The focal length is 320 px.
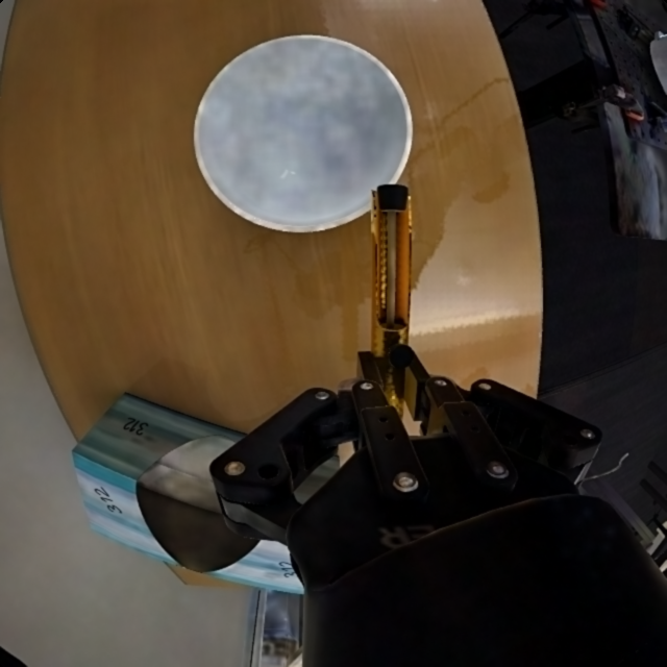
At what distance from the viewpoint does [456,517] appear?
0.07 m

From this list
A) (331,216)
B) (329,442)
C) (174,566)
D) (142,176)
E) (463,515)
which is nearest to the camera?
(463,515)

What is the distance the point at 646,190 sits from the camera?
0.951 ft

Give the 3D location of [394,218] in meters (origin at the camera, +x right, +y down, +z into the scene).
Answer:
(0.028, -0.052, 0.139)

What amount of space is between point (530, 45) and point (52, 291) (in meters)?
1.65

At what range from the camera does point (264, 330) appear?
0.26 m

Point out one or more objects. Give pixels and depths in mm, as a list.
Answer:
- striped cardboard box [102,456]: 194 mm
- bowl [334,123]: 201 mm
- gold desoldering pump [392,340]: 148 mm

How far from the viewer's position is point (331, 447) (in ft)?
0.41

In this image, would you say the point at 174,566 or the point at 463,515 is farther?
the point at 174,566

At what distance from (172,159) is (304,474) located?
248 millimetres

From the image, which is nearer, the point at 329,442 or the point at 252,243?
the point at 329,442

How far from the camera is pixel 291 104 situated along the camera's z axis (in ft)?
0.63

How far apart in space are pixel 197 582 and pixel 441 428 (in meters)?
0.55

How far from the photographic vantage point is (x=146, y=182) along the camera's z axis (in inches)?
8.54

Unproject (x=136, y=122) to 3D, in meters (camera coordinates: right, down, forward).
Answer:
(-0.168, -0.180, 0.198)

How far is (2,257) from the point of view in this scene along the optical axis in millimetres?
224

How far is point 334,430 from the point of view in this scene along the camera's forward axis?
0.12 m

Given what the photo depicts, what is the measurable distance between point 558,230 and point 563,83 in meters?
0.80
